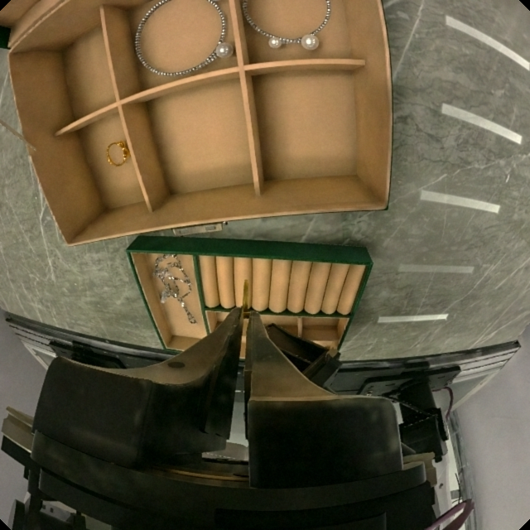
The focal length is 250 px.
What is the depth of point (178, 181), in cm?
18.3
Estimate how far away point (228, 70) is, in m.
0.110
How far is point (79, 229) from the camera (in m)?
0.166
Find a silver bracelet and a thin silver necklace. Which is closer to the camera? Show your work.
Silver bracelet: at (219, 50), depth ≈ 11.6 cm
Thin silver necklace: at (166, 295), depth ≈ 24.5 cm
Compare the depths: 11.6 < 24.5
Closer to the camera: silver bracelet
